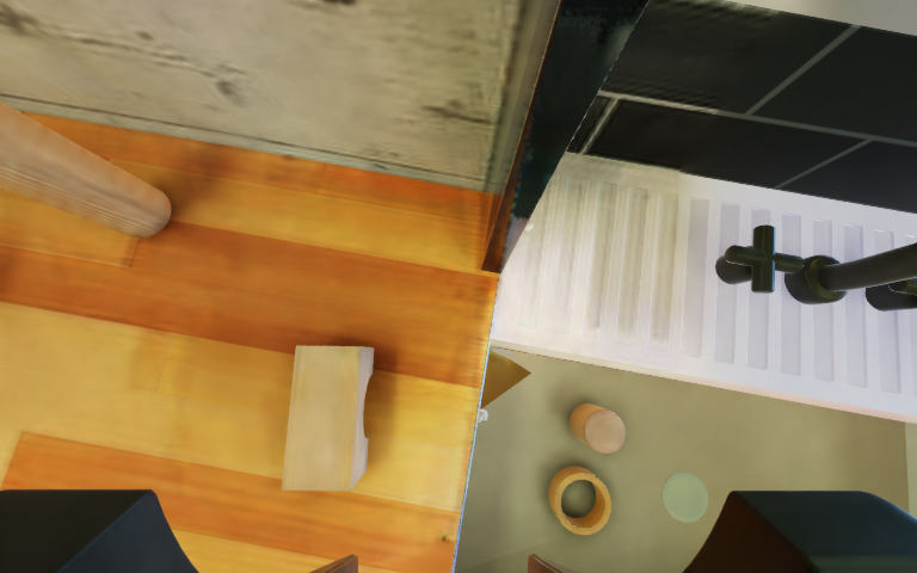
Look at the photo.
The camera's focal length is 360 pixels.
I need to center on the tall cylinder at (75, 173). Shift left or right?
left

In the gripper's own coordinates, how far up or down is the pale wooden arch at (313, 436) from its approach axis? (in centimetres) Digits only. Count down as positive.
-3

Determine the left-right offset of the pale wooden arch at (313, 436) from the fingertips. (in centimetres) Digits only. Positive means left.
6

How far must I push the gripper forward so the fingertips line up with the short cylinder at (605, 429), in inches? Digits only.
4

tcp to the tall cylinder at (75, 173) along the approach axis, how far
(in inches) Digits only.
2

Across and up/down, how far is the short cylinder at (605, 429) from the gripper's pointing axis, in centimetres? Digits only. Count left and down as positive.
-11, 2

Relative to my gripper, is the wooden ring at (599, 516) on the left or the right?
right

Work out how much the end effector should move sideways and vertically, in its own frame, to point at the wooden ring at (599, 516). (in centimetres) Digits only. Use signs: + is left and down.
-11, 8

